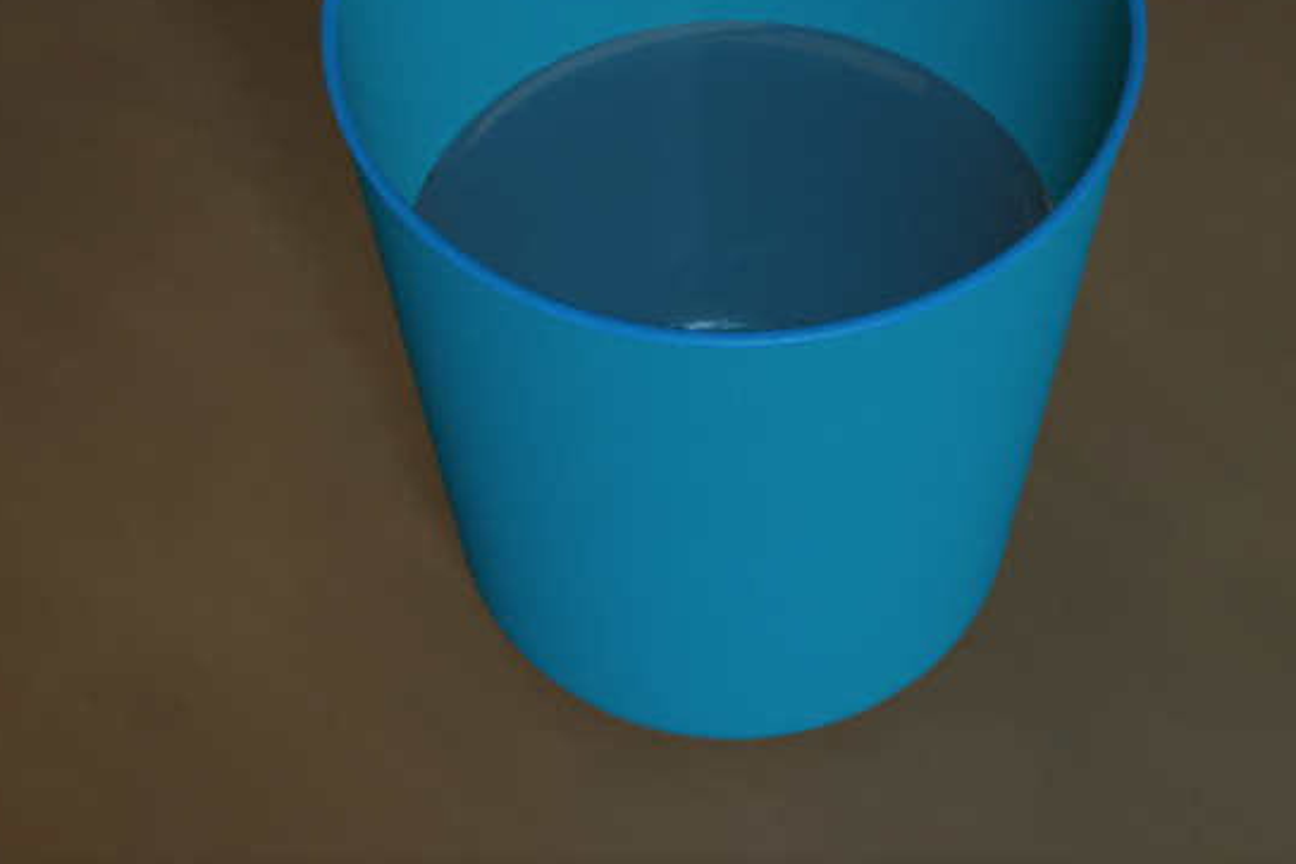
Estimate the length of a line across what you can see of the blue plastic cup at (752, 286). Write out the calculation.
Physical size ≈ 6.4 cm
Edges: (389, 286), (1078, 286)
Size in the image = 1078 − 389 = 689 px
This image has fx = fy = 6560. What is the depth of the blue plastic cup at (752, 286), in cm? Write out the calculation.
Depth = focal length × physical size / size in the image = 6560 × 6.4 / 689 = 60.9 cm
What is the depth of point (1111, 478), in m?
0.68
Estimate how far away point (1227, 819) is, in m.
0.66
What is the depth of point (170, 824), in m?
0.66
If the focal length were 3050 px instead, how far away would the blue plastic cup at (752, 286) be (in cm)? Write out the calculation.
Depth = focal length × physical size / size in the image = 3050 × 6.4 / 689 = 28.3 cm
